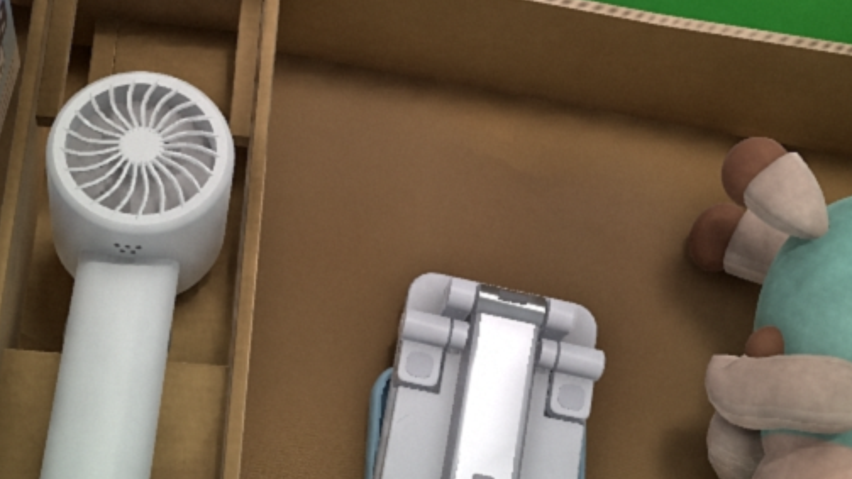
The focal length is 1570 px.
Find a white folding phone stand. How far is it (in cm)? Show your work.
Location: (468, 434)
Edges: (386, 401), (584, 435)
Size in pixels = sqrt((584 - 386)**2 + (435 - 401)**2) = 201 px
True size ~ 6.6 cm
Distance = focal length * true size / size in pixels = 1570 * 6.6 / 201 = 51.6 cm
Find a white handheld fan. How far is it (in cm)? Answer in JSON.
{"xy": [161, 170], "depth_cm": 46.1}
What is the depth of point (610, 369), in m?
0.55
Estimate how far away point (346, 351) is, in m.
0.54
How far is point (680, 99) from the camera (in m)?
0.58
